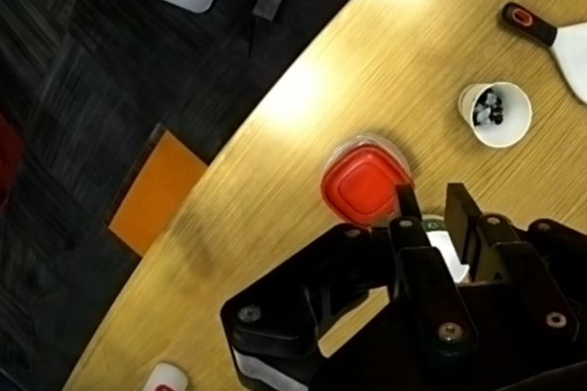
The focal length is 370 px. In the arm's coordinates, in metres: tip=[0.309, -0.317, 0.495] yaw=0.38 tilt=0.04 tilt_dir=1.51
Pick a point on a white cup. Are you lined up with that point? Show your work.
White cup: pixel (517, 102)
Going straight down, the gripper lands at: (374, 95)
Error right in the image ~ 0.199 m
Error up in the image ~ 0.005 m
Image right, in the arm's axes = (cos(yaw), sin(yaw)) = (cos(0.38), sin(0.38)) = (0.929, 0.371)
Image up, in the arm's axes = (-sin(yaw), cos(yaw)) = (-0.371, 0.929)
Move = error right * image right + error up * image up = 0.199 * (0.929, 0.371) + 0.005 * (-0.371, 0.929) = (0.183, 0.078) m
New position = tip + move = (0.309, -0.317) + (0.183, 0.078) = (0.492, -0.239) m
Length of the move = sqrt(0.183**2 + 0.078**2) = 0.199 m
Lined up (within 0.02 m)? 0.199 >= 0.02, so no
